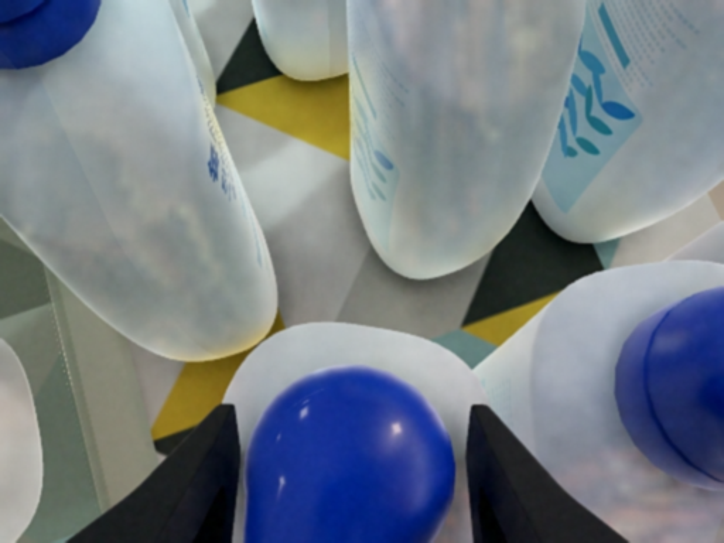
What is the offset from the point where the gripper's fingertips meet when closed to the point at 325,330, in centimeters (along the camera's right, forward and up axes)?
(-0.6, 1.6, 1.7)

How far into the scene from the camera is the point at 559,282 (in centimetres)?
35.4

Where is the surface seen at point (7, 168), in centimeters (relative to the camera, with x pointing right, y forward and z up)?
(-8.6, 16.9, 2.5)

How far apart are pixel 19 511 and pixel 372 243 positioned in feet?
0.633

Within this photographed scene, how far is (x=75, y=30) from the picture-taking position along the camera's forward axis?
154 mm

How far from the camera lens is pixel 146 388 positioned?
1.109 feet

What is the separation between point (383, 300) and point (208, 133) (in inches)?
6.86

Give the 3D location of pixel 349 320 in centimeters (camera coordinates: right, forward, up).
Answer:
(-0.6, 34.8, -2.4)

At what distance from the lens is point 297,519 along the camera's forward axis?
0.094 m

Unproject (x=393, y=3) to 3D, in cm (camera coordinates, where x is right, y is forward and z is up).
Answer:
(0.8, 18.1, 7.0)

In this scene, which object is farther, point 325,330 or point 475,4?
point 475,4

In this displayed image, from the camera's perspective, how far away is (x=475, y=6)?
0.583 ft

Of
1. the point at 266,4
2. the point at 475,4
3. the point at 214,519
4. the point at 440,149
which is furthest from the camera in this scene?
the point at 266,4

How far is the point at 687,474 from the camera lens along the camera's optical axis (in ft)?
0.410

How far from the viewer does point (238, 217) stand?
0.226m

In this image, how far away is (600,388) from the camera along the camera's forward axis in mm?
139

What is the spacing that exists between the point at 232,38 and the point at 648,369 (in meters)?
0.330

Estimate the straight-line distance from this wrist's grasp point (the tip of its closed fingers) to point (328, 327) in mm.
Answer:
25

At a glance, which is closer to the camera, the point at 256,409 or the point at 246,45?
the point at 256,409

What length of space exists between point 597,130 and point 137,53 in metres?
0.177

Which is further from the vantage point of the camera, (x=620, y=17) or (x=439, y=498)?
(x=620, y=17)

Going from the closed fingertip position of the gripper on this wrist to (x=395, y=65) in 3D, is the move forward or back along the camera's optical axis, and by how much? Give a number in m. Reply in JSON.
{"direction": "forward", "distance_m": 0.059}

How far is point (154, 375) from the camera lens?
340 millimetres

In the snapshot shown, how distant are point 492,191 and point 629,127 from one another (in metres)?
0.060

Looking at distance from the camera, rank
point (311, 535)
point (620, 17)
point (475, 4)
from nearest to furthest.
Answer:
1. point (311, 535)
2. point (475, 4)
3. point (620, 17)

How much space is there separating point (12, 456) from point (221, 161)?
0.381 ft

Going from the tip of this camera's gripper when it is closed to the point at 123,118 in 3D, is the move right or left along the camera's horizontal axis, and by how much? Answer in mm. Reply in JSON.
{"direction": "left", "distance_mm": 56}
